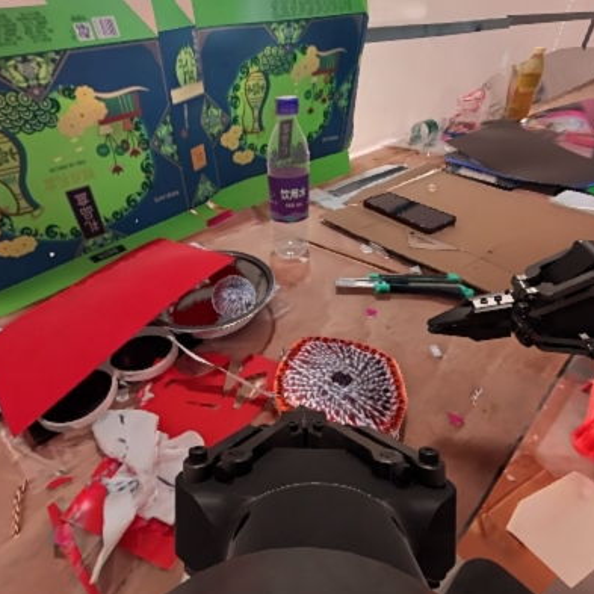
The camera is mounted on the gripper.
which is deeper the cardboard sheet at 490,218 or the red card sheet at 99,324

the cardboard sheet

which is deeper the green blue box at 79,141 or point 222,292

the green blue box at 79,141

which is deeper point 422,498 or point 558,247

point 558,247

